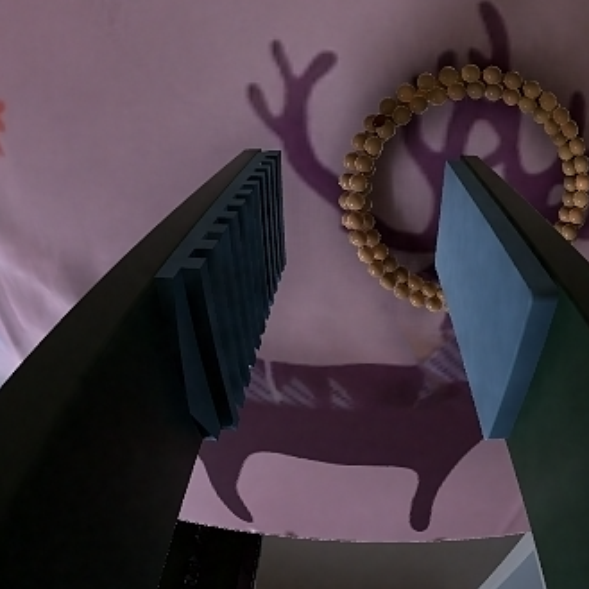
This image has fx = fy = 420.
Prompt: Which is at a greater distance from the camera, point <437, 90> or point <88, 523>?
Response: point <437, 90>

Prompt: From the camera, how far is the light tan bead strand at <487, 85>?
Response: 7.7 centimetres

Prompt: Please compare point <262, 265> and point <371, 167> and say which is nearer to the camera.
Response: point <262, 265>

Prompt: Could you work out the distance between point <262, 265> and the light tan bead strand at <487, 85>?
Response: 6.3 centimetres

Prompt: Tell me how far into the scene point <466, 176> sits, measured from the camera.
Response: 6.2 centimetres

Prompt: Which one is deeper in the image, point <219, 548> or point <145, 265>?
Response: point <219, 548>

